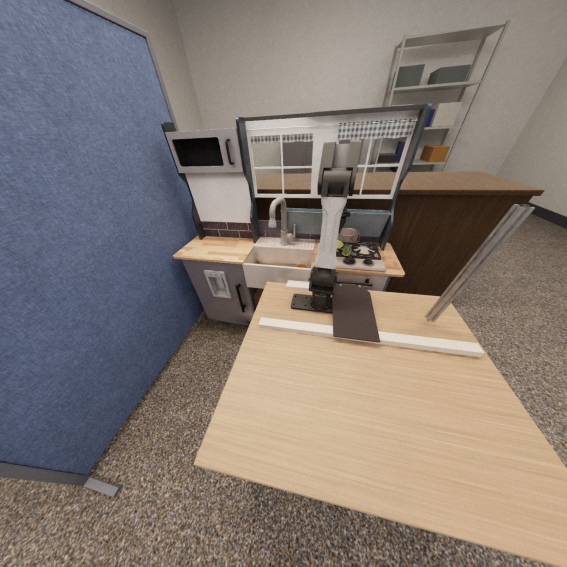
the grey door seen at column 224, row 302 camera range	112 cm.
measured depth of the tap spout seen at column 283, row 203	86 cm.
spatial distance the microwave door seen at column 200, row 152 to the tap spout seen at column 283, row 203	41 cm.
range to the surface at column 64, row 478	63 cm.
